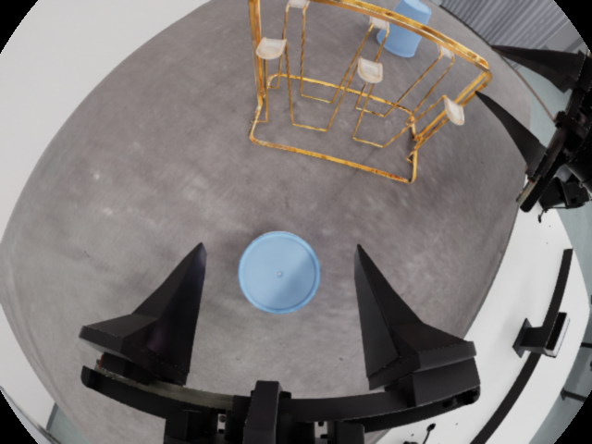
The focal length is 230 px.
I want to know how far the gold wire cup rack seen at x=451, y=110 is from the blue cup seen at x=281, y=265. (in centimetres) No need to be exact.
19 centimetres

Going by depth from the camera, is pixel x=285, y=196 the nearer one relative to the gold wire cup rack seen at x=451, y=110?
Nope

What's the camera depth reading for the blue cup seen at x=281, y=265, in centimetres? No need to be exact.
16 centimetres

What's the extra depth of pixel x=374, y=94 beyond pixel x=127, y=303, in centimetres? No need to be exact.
7 centimetres

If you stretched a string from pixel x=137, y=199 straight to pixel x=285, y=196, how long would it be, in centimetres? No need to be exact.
20 centimetres

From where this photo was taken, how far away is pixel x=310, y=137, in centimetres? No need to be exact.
29 centimetres

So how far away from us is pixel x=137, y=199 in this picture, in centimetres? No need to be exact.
26 centimetres

